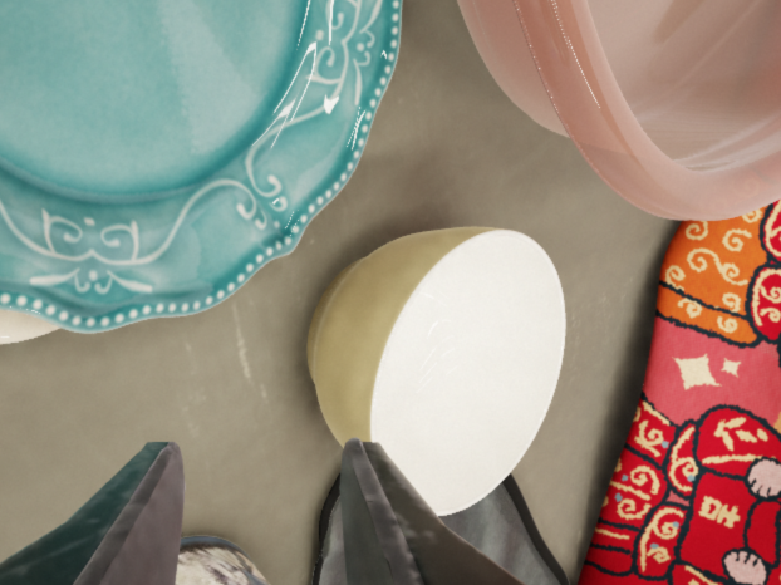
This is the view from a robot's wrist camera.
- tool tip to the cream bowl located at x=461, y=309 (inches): 11.5
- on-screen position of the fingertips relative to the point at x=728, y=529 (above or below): above
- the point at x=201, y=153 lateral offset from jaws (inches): 1.2 to the left
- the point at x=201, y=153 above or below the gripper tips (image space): above
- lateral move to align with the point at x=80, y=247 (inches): 2.4 to the left
